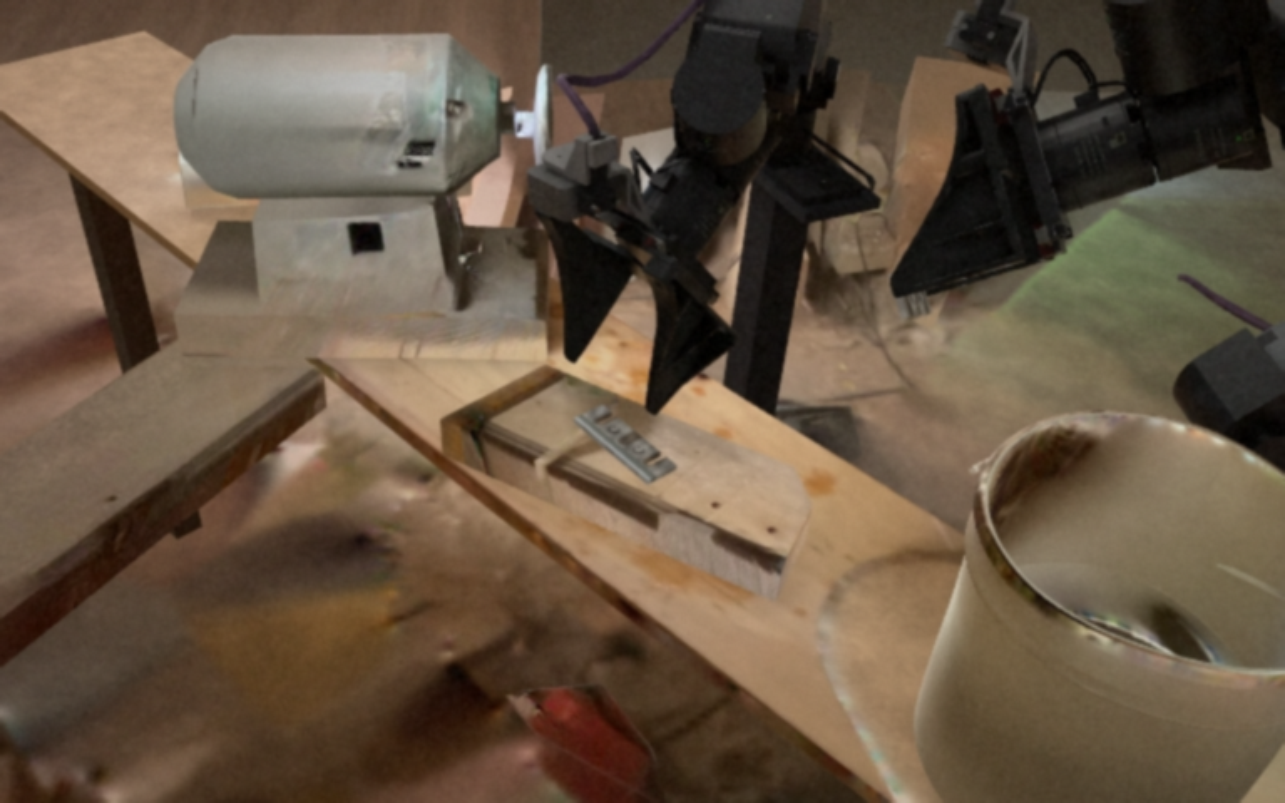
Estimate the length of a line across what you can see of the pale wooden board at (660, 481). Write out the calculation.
True size ≈ 27.1 cm
Edge pixels: (474, 401), (804, 543)
Size in pixels = √((804 − 474)² + (543 − 401)²) = 359 px
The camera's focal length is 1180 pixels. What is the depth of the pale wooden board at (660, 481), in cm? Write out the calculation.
Distance from the camera = focal length × true size ÷ size in pixels = 1180 × 27.1 ÷ 359 = 89.1 cm
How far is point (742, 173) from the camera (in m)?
0.80
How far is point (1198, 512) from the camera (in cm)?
68.9
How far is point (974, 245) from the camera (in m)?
0.68
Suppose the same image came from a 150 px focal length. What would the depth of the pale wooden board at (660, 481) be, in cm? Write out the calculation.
Distance from the camera = focal length × true size ÷ size in pixels = 150 × 27.1 ÷ 359 = 11.3 cm
